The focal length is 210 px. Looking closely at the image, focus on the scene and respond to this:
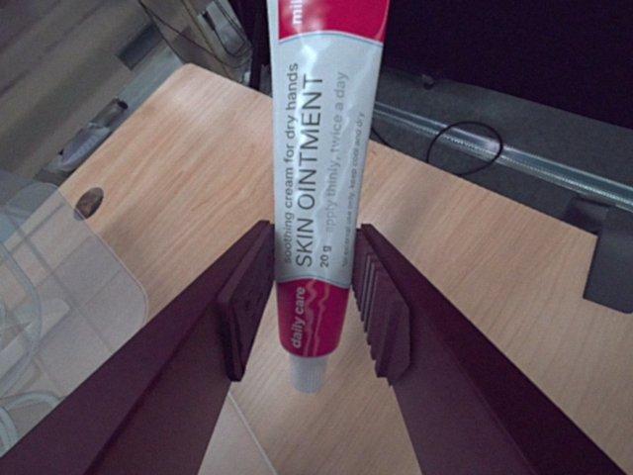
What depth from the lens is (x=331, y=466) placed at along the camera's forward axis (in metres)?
0.12

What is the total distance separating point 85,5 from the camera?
75.2cm

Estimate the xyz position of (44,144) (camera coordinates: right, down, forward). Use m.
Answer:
(-1.125, -0.382, 0.854)

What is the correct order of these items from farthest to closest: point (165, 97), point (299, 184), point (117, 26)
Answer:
point (117, 26) → point (165, 97) → point (299, 184)

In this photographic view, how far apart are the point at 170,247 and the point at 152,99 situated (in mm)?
266

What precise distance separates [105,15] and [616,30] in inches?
65.77

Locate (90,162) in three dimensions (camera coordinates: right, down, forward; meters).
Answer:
(-0.332, -0.110, 0.304)

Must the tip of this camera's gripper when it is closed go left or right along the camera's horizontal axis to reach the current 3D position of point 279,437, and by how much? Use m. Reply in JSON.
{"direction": "left", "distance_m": 0.024}

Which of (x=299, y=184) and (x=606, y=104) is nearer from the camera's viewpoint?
(x=299, y=184)

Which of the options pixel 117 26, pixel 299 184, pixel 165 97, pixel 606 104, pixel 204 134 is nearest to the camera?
pixel 299 184

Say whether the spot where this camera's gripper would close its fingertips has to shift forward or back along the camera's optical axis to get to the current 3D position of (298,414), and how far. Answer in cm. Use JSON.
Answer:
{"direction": "forward", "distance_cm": 5.8}

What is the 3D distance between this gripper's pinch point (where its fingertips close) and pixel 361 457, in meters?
0.14

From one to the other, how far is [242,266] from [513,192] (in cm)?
97.2

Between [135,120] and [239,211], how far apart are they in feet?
0.89

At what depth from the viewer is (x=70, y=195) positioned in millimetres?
289

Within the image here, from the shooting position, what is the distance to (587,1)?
0.55m

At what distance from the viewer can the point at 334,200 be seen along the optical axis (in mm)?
63

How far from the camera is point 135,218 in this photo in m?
0.24

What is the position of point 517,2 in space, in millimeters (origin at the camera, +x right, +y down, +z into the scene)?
(615, -718, 632)

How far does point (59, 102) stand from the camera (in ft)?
2.71

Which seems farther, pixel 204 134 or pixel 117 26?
pixel 117 26

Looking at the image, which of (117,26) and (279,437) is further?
(117,26)

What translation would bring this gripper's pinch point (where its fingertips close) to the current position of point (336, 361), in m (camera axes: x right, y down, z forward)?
(0.015, 0.080, 0.062)

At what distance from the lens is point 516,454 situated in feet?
0.06

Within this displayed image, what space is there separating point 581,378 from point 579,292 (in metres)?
0.05

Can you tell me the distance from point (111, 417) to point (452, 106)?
1.18 m

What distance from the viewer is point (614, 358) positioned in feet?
0.36
